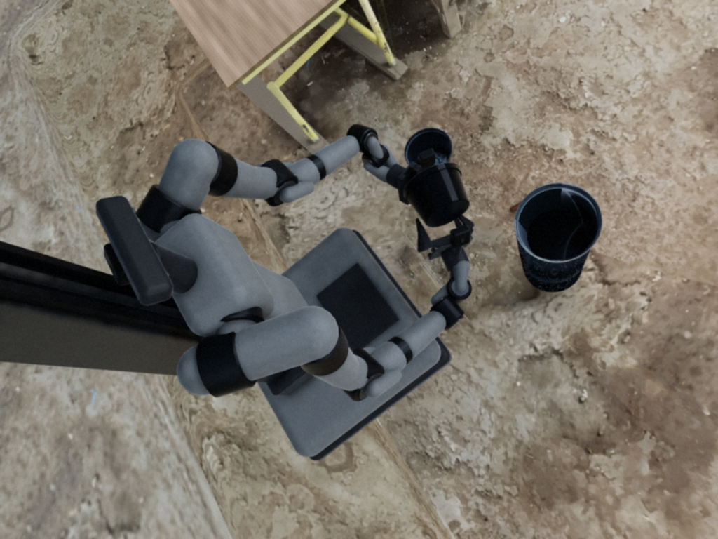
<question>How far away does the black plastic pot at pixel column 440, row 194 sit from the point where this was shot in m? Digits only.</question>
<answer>1.14</answer>
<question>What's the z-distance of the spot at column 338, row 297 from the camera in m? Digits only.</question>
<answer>1.39</answer>
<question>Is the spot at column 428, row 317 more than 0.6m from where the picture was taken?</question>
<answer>yep</answer>
